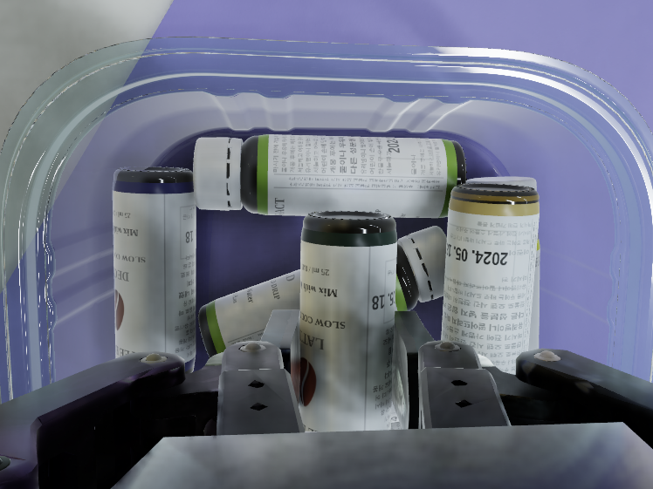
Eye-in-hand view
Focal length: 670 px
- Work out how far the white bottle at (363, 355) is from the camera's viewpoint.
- Close to 15.8cm.
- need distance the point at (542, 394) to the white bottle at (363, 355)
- Best guess: 4.5cm.
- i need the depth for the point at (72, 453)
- Depth: 10.7cm.
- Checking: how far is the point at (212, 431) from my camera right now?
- I'd estimate 13.2cm.
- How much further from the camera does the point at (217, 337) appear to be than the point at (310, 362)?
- by 3.1cm
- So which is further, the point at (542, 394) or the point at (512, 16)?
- That's the point at (512, 16).
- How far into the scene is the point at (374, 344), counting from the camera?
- Roughly 15.9cm.
